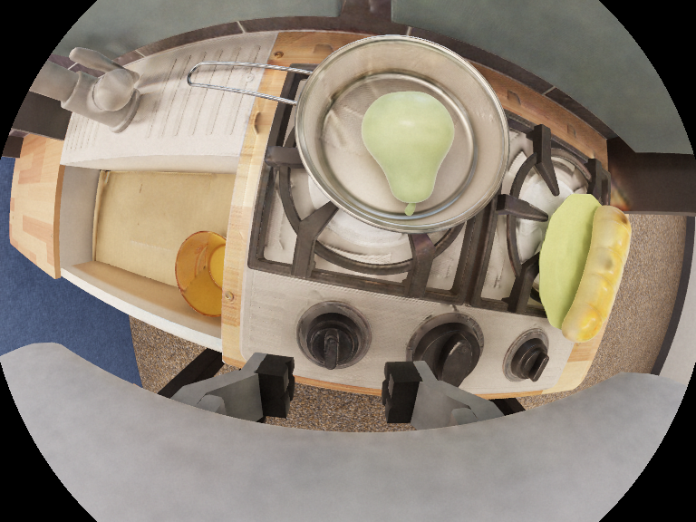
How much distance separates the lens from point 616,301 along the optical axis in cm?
69.4

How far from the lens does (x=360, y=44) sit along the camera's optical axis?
8.5 cm

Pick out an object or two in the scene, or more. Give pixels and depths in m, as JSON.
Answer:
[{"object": "stove knob", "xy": [343, 339], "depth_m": 0.142}, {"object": "bread", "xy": [593, 310], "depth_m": 0.101}, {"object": "tap", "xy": [120, 91], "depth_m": 0.102}, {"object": "green pear", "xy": [404, 143], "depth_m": 0.085}]

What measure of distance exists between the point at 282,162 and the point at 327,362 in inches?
4.51

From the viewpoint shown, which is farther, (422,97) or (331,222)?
(331,222)

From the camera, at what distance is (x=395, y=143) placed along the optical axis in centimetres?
8.6

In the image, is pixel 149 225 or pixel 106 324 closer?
pixel 149 225

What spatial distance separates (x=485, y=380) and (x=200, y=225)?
1.066ft

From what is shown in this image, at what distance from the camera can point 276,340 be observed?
0.521 feet

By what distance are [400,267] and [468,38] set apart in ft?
0.467

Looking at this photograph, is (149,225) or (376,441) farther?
(149,225)

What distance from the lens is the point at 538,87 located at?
128 mm

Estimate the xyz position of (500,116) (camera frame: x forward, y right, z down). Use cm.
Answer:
(8.7, 7.1, -6.7)

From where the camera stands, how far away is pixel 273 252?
150 millimetres

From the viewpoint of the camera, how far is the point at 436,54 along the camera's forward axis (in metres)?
0.087

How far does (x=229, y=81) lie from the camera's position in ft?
0.469

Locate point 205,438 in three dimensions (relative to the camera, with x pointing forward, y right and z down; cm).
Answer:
(2.9, -2.3, 2.9)

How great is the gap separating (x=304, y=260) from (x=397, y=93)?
0.304 ft
